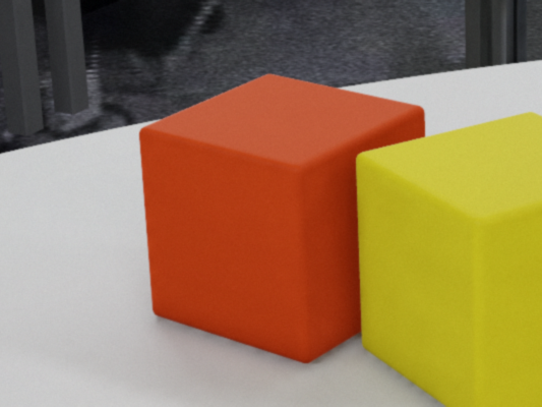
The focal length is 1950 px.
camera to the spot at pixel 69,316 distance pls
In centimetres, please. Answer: 48.3 centimeters
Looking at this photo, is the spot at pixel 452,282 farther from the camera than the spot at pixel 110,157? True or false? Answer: False
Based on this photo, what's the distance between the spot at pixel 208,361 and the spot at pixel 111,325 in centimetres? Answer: 3.3 centimeters
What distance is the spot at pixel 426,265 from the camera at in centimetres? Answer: 42.2 centimeters
